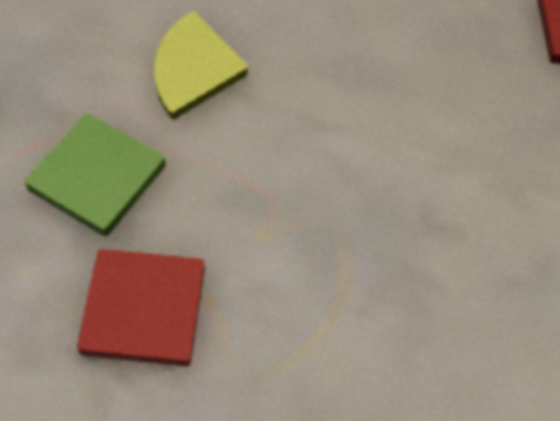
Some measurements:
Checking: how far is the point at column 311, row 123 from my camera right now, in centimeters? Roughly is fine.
The camera is 23 centimetres from the point at column 311, row 123.

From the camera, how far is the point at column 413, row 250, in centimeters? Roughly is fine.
About 21 centimetres.

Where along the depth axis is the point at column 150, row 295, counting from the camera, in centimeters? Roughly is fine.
Estimated at 19 centimetres.

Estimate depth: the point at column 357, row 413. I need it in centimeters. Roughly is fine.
It's roughly 19 centimetres from the lens.

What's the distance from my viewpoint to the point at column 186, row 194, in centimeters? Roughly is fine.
It's 21 centimetres away.

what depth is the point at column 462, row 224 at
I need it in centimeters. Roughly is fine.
It's about 21 centimetres away.

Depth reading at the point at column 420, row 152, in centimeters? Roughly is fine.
I'd say 22 centimetres.

